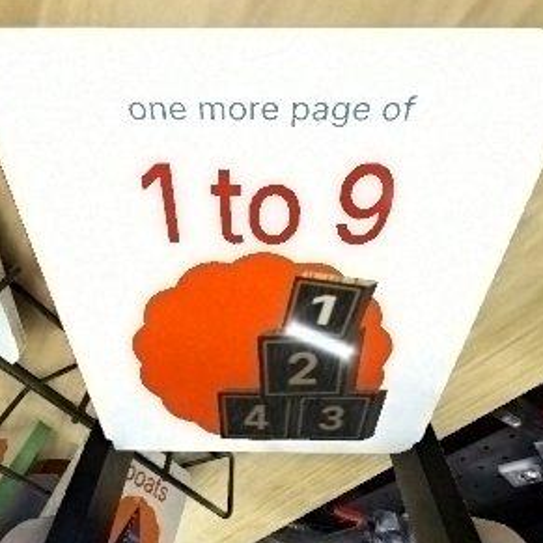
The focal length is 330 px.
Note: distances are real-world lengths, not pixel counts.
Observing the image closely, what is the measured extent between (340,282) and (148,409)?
60 mm

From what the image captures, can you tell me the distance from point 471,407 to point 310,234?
0.745 ft

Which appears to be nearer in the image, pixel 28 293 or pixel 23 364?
pixel 28 293

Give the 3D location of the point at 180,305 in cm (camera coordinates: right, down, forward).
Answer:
(-1.9, 0.7, 6.7)

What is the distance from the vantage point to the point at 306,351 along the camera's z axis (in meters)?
0.075

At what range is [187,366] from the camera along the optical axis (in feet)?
0.251

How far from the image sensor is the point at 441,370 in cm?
8.0

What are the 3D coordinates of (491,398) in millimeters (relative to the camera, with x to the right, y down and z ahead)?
(139, 83, 219)

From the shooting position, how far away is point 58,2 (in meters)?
0.112

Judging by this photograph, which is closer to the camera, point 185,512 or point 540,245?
point 540,245

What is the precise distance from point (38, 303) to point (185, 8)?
0.541 ft

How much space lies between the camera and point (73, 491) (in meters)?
0.079

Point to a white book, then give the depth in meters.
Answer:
(293,277), 0.065 meters

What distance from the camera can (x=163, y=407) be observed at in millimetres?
84

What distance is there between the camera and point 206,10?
11.3 cm

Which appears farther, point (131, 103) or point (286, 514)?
point (286, 514)

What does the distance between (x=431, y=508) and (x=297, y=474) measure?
23.0 centimetres

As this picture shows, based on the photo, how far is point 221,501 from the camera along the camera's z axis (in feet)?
1.032
